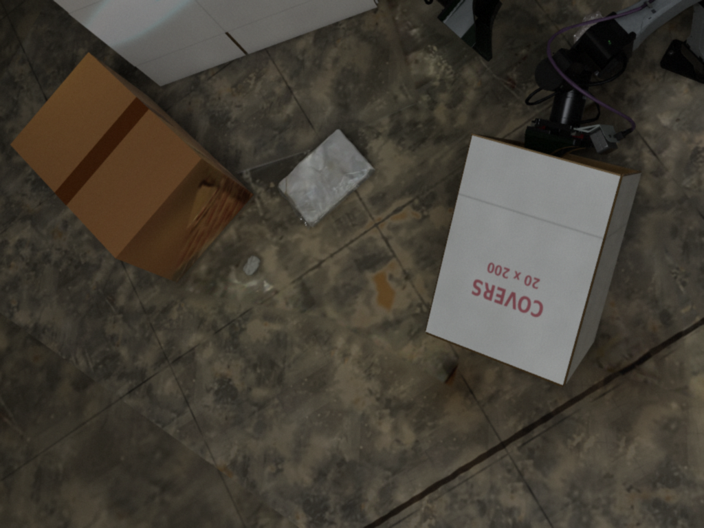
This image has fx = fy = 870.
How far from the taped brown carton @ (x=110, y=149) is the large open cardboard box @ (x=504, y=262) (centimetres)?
102

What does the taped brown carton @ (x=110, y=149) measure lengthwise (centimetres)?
53

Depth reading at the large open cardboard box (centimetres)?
154

